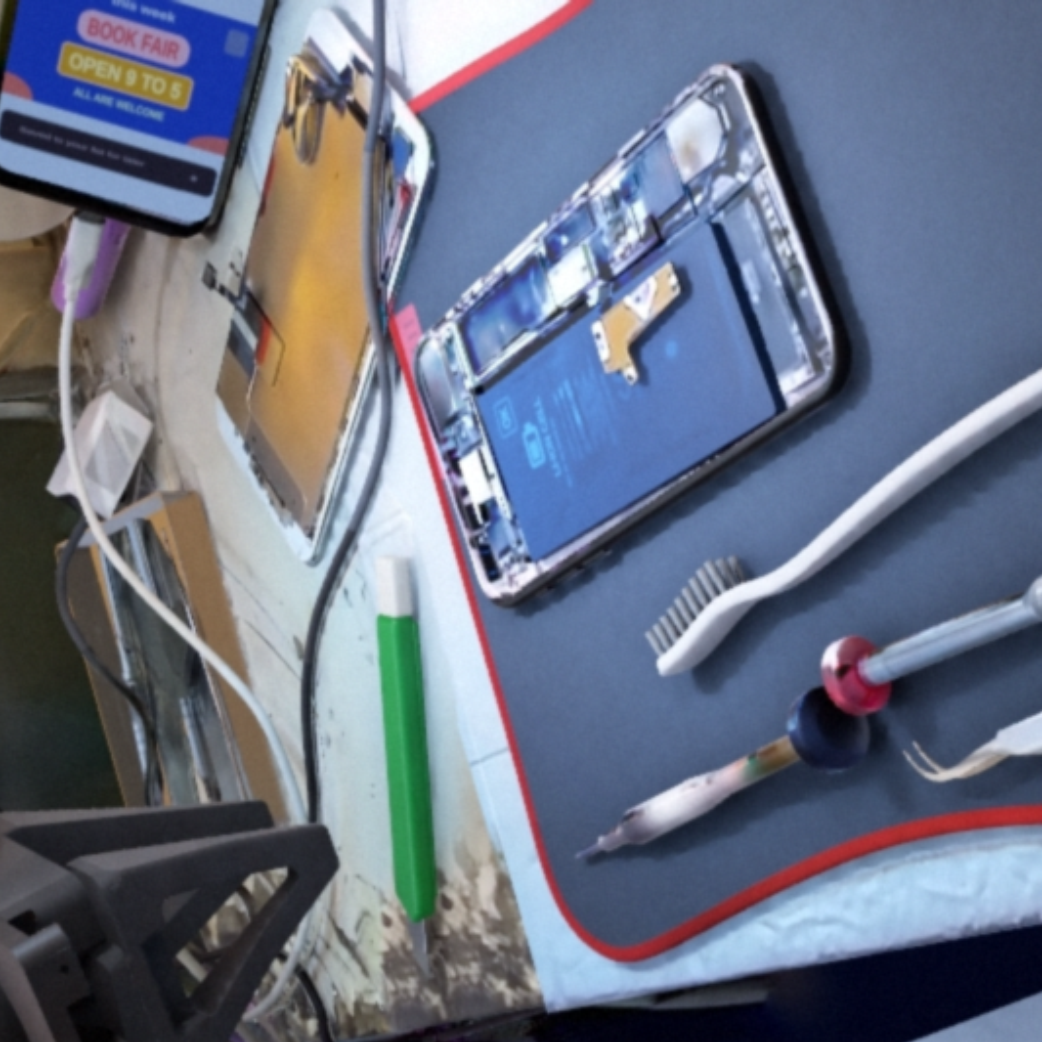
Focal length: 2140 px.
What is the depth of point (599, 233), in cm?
50.8
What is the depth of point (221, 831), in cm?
61.7
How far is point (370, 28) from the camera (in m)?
0.582
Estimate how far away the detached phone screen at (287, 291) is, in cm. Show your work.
Actual size ≈ 13.8 cm
Edges: (285, 95), (291, 549)
Size in pixels = √((291 - 285)² + (549 - 95)²) = 454 px
Depth = focal length · actual size / size in pixels = 2140 · 13.8 / 454 = 65.0 cm
